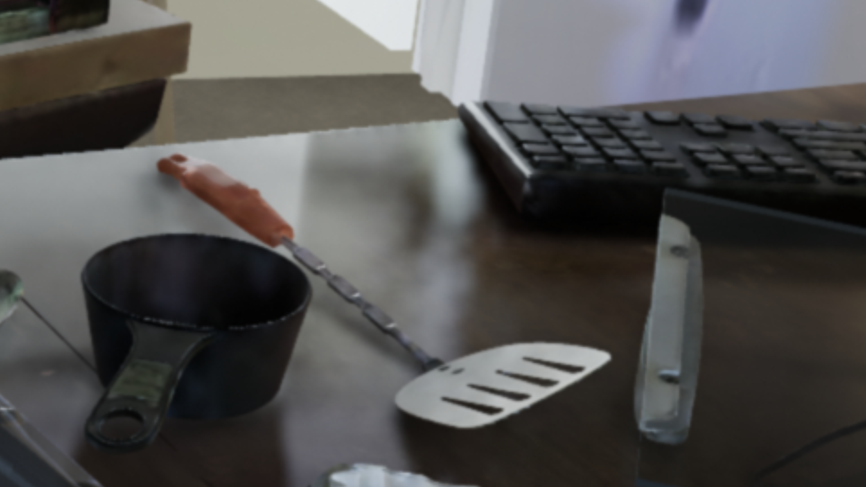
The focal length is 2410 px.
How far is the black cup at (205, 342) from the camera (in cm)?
84.6
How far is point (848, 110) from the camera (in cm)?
131.1
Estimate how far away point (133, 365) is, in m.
0.80
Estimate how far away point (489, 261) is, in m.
1.03
